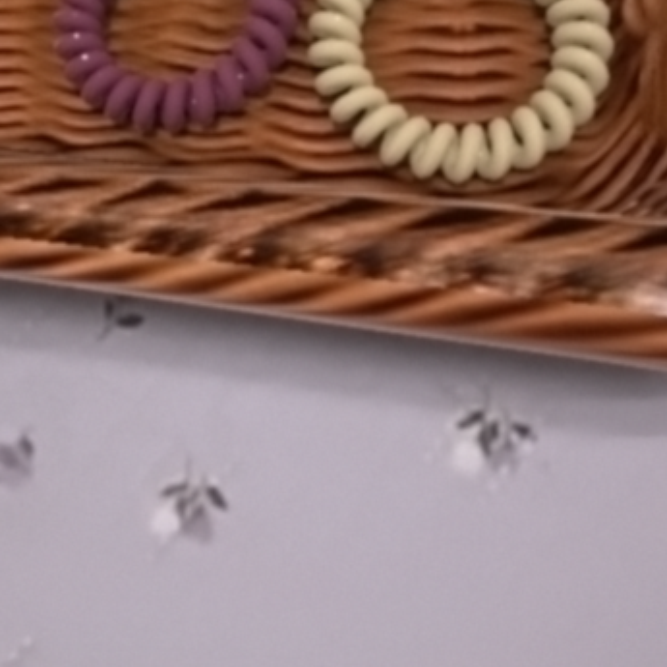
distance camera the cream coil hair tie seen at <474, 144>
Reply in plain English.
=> The camera sees the cream coil hair tie seen at <474, 144> at a depth of 5.3 inches.
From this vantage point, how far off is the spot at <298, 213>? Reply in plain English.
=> The camera depth at the spot at <298, 213> is 3.4 inches.
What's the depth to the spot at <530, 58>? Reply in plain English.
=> Looking through the camera, the spot at <530, 58> is about 5.9 inches away.
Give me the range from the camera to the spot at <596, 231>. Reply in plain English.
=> From the viewpoint of this photo, the spot at <596, 231> is 3.3 inches away.
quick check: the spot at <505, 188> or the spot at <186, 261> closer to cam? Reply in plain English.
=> For the spot at <505, 188> versus the spot at <186, 261>, closer to the camera is the spot at <186, 261>.
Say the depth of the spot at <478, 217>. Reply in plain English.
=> Relative to the camera, the spot at <478, 217> sits at a depth of 3.4 inches.
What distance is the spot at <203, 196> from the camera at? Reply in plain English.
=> The spot at <203, 196> appears at a camera distance of 3.4 inches.
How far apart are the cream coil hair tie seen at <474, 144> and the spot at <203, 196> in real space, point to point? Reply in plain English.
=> The distance from the cream coil hair tie seen at <474, 144> to the spot at <203, 196> is 2.5 inches.
